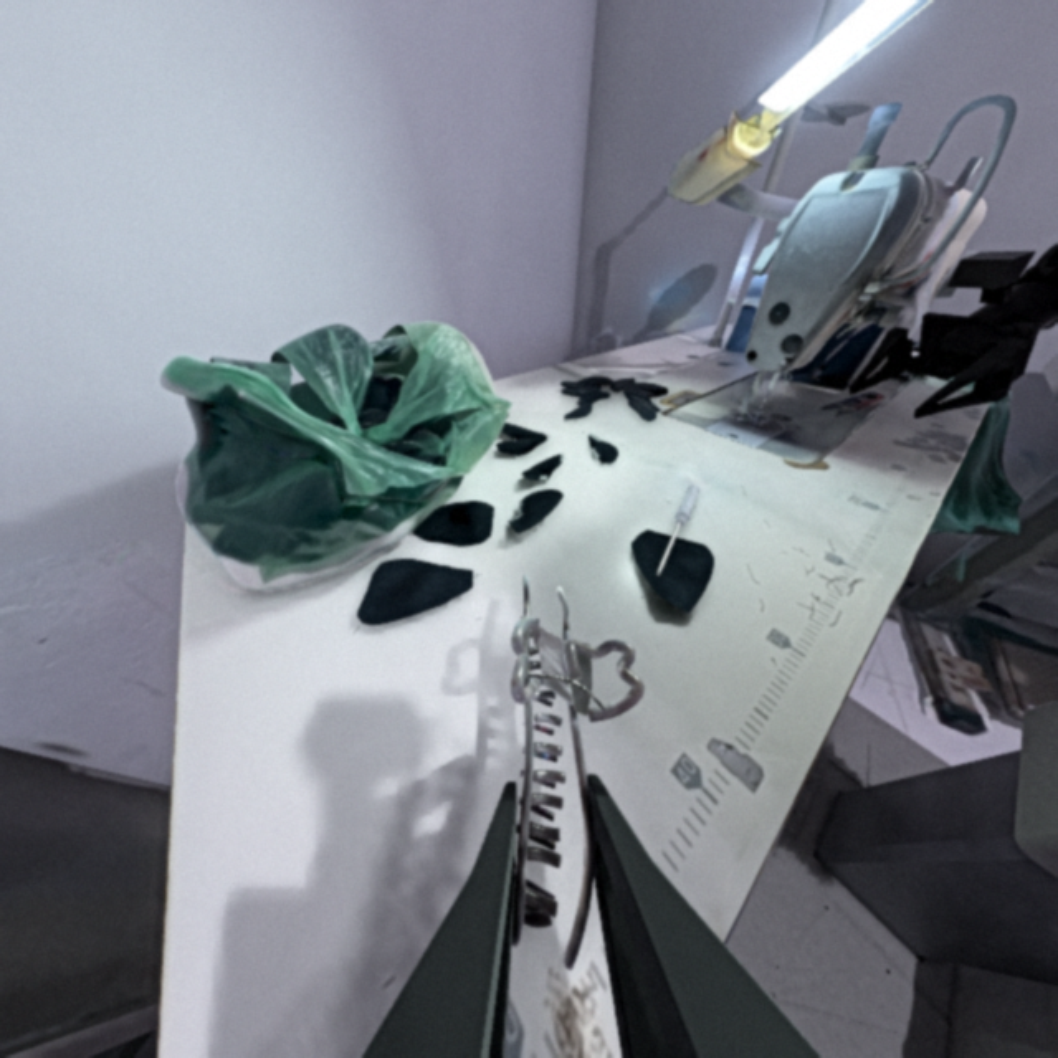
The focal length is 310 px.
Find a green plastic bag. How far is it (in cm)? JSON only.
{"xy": [270, 463], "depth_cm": 19.1}
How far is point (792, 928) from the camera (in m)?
0.418
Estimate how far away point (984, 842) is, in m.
0.296
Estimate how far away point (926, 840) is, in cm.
34.1
